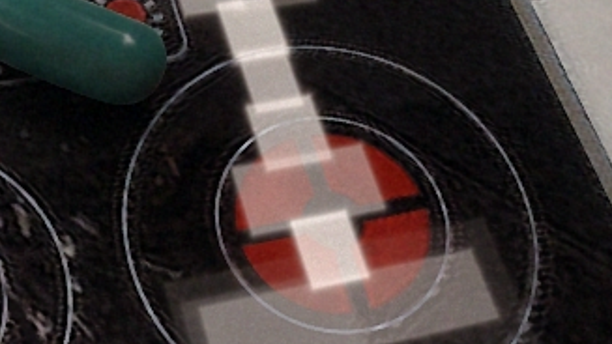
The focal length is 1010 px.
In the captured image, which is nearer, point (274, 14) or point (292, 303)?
point (292, 303)

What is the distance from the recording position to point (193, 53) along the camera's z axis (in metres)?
0.277

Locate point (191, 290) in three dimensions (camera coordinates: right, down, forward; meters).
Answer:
(-0.028, 0.029, 0.243)

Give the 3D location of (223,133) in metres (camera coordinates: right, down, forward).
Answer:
(-0.022, -0.010, 0.266)

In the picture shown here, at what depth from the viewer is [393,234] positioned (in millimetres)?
261

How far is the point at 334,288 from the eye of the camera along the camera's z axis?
25.0cm

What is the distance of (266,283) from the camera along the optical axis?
9.75 inches

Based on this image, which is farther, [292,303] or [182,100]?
[182,100]

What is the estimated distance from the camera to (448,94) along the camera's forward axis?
28.6 centimetres

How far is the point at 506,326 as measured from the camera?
0.835 ft

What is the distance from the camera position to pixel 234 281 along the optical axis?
0.246 meters

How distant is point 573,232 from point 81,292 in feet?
0.421

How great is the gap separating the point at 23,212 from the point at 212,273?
0.161 ft

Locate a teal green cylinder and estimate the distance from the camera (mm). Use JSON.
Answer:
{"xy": [23, 38], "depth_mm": 245}

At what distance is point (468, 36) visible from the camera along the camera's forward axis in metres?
0.298

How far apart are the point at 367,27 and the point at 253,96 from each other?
4.3 centimetres

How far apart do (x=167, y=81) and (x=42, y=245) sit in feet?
0.191
